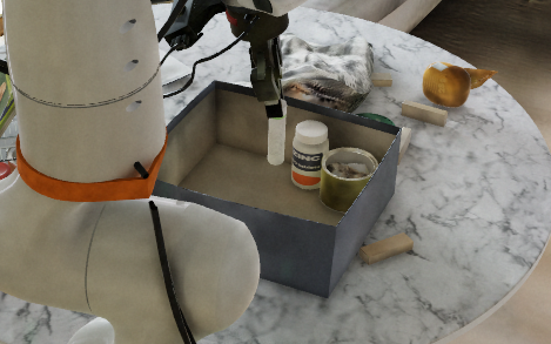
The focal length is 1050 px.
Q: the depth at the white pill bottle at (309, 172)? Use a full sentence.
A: Measured from the camera, the white pill bottle at (309, 172) is 5.1 ft away.
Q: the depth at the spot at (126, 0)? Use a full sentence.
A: Measured from the camera, the spot at (126, 0) is 2.4 ft away.
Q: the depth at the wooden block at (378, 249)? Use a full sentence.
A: Measured from the camera, the wooden block at (378, 249) is 4.7 ft away.
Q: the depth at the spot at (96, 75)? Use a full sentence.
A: Measured from the camera, the spot at (96, 75) is 2.4 ft away.
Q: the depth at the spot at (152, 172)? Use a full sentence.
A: Measured from the camera, the spot at (152, 172) is 2.6 ft away.
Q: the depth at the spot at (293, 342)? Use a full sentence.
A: Measured from the camera, the spot at (293, 342) is 4.3 ft away.
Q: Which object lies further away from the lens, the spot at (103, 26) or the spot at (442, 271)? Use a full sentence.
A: Of the pair the spot at (103, 26) and the spot at (442, 271), the one farther out is the spot at (442, 271).
